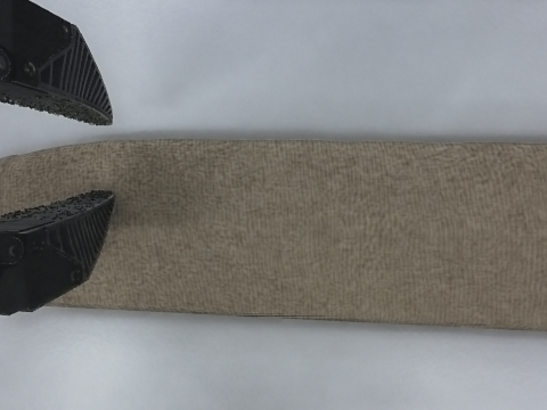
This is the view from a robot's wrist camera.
the point at 197,100 range from camera:
9 inches
depth to the point at 460,231:
7 inches
dist the point at 481,399 to the point at 451,55:
7 inches
the point at 516,175 depth value:
7 inches
the point at 345,301 camera depth:
8 inches
the point at 221,6 depth (from camera):
9 inches
